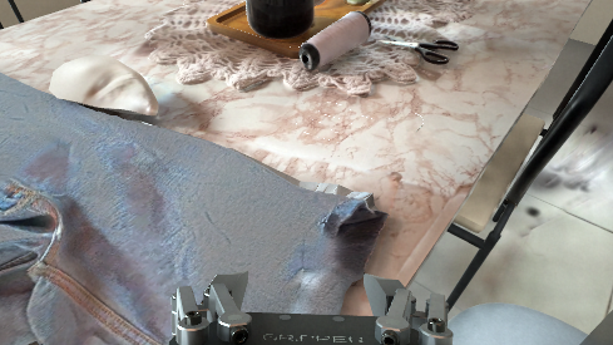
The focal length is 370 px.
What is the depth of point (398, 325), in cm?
11.9
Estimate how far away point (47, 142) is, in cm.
43.5
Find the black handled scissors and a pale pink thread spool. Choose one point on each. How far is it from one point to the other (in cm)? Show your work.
Black handled scissors: pixel (419, 50), depth ~ 58.4 cm
Pale pink thread spool: pixel (331, 48), depth ~ 53.9 cm
Offset in the image plane ~ 14.4 cm
Depth offset = 58.4 - 53.9 = 4.5 cm
Total distance = sqrt(offset in the image plane**2 + depth offset**2) = sqrt(14.4**2 + 4.5**2) = 15.1 cm
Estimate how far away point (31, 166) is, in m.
0.407
